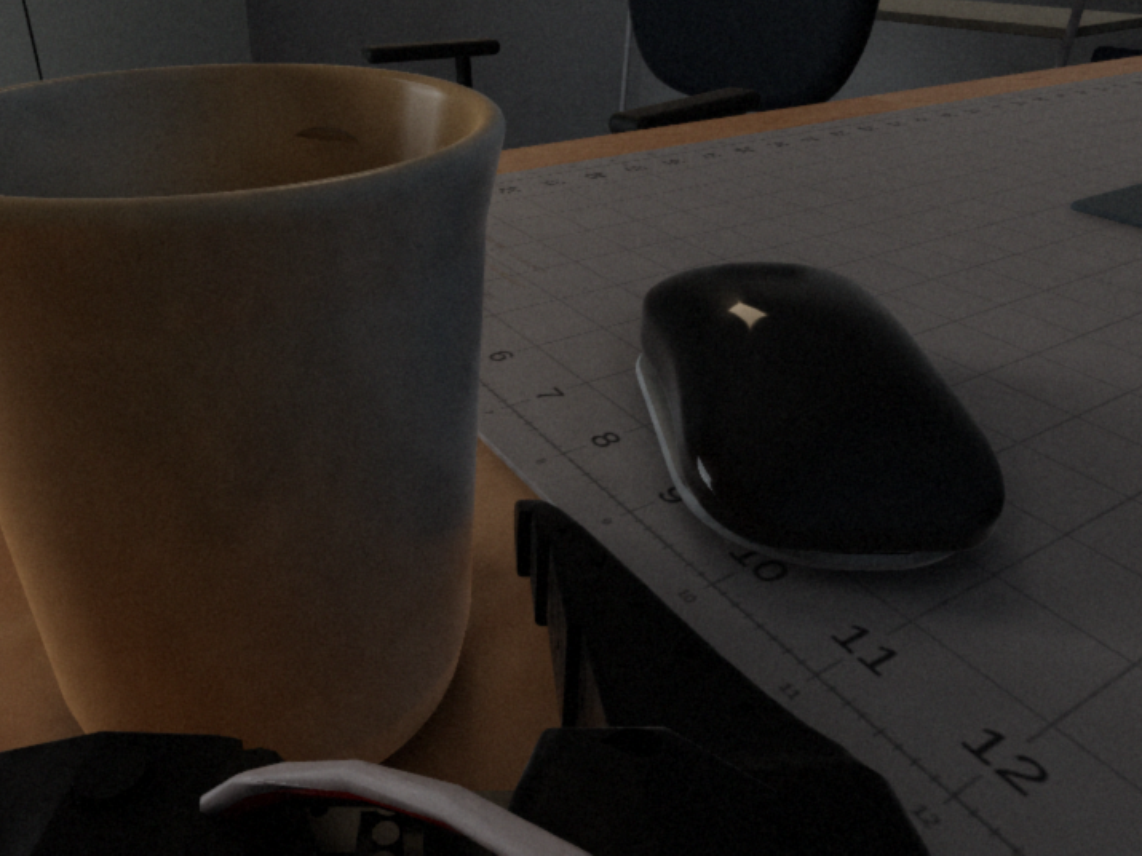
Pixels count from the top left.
In camera coordinates, the mug @ [205, 259] has a depth of 79 millimeters.
The estimated distance from the black computer mouse @ [799, 441] to the shelf @ [1077, 16] is 1777 millimeters.
The black computer mouse @ [799, 441] is approximately 62 millimeters in width.
